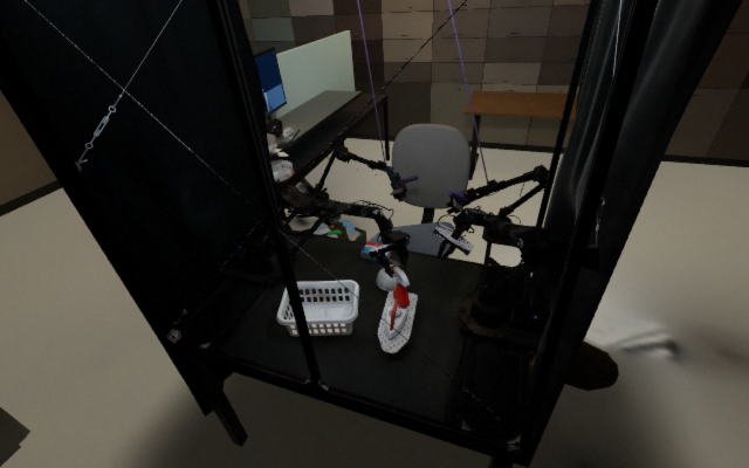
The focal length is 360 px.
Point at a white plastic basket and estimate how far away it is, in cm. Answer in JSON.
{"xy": [334, 321], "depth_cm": 119.3}
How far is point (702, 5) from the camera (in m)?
0.387
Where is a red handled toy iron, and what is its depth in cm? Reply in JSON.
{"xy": [392, 315], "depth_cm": 120.7}
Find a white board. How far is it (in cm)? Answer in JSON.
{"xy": [390, 346], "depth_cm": 118.6}
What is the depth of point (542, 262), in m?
0.901
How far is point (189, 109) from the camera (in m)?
1.262
